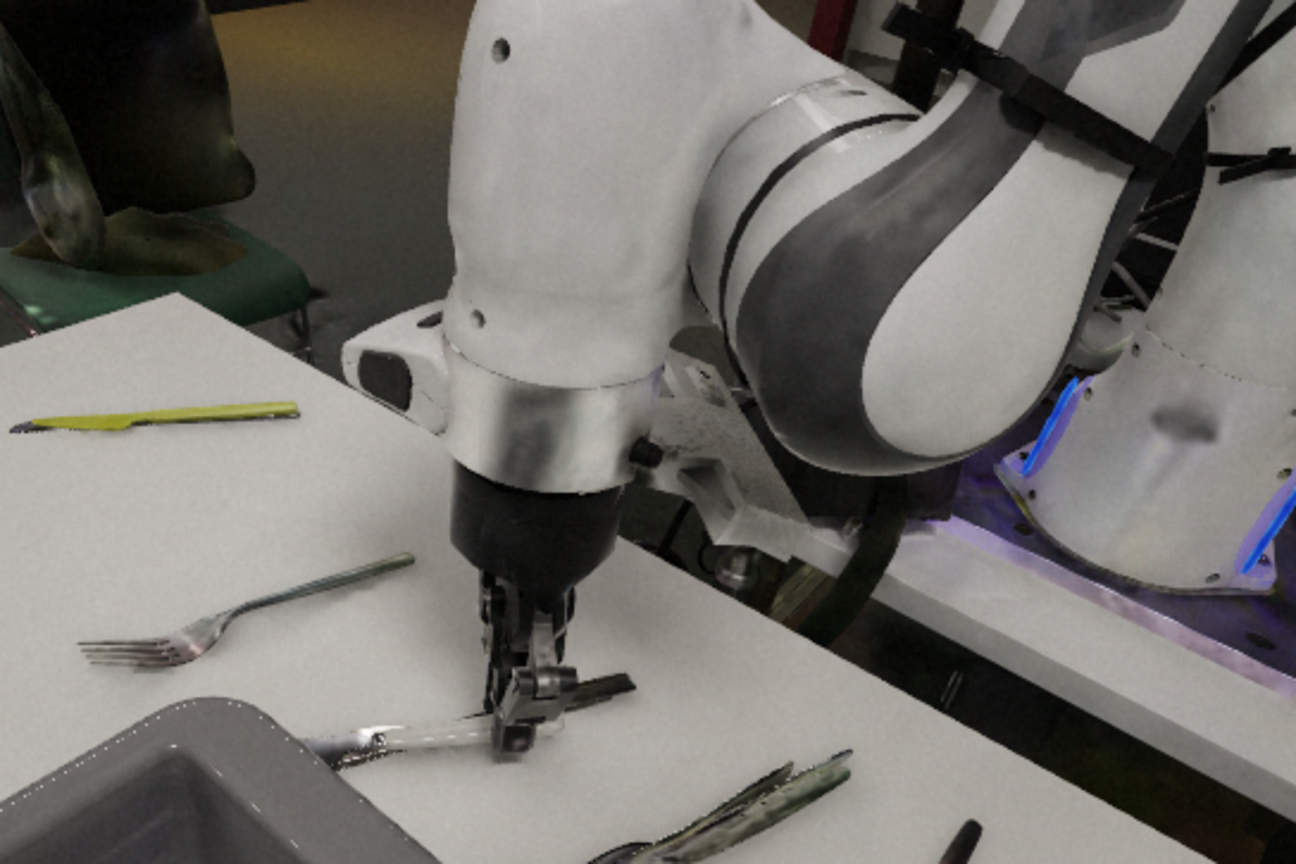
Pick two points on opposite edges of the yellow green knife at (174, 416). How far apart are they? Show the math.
True span: about 17.1 cm
Edge pixels: (50, 426), (297, 408)
Span in pixels = sqrt((297 - 50)^2 + (426 - 408)^2) = 248 px
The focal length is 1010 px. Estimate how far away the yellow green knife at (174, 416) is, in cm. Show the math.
Distance = focal length * true span / span in pixels = 1010 * 17.1 / 248 = 69.6 cm
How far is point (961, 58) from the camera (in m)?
0.271
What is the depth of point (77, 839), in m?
0.375
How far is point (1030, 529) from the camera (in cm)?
70.1
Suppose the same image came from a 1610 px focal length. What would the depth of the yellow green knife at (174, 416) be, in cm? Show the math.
Distance = focal length * true span / span in pixels = 1610 * 17.1 / 248 = 111.0 cm
